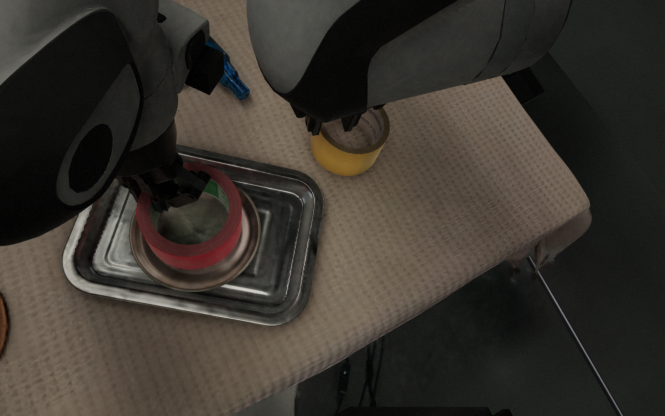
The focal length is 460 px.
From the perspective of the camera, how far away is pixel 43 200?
0.185 metres

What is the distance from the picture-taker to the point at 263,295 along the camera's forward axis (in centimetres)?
51.6

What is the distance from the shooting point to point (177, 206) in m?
0.434

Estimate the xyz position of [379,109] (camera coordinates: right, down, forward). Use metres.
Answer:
(0.059, -0.122, 0.577)

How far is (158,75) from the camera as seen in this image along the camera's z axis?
280 mm

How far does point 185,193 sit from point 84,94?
0.704ft

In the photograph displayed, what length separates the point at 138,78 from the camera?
0.226 m

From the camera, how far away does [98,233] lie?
508mm

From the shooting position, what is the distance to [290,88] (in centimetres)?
23.1

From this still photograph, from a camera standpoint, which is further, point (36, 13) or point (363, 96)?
point (363, 96)

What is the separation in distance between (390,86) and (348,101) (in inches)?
0.94

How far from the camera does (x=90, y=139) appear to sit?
197 millimetres

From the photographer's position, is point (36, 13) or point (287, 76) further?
point (287, 76)

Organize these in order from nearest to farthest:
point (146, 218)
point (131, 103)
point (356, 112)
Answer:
point (131, 103) → point (356, 112) → point (146, 218)

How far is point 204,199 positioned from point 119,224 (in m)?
0.096

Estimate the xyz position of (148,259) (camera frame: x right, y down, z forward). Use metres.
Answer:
(-0.200, 0.056, 0.503)

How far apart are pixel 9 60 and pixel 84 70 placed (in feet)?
0.085
